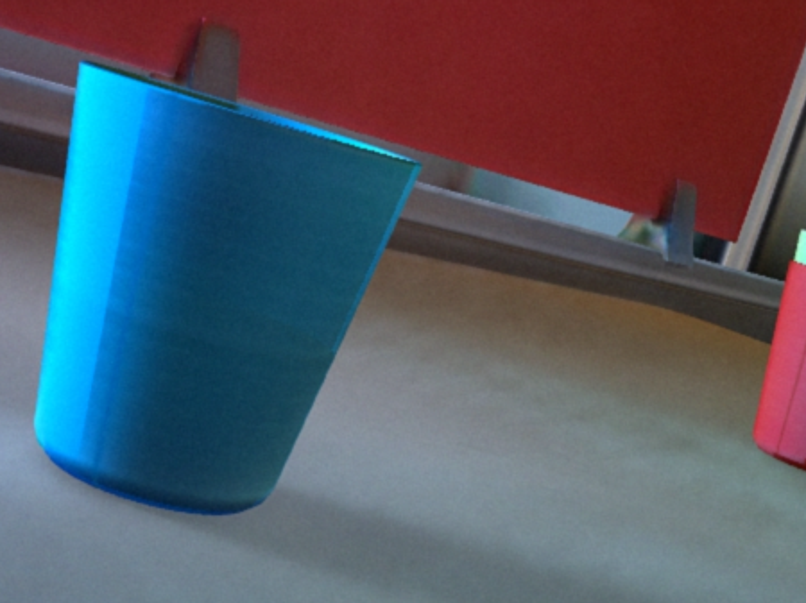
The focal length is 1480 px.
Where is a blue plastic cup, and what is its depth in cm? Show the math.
Location: (169, 337)
Edges: (133, 501), (252, 109)
Span in the image = sqrt((252 - 133)^2 + (501 - 109)^2) = 410 px
Actual span: about 8.4 cm
Distance = focal length * actual span / span in the image = 1480 * 8.4 / 410 = 30.3 cm
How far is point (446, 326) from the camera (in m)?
0.761
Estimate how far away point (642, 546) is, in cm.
41.1
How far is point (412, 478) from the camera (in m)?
0.408
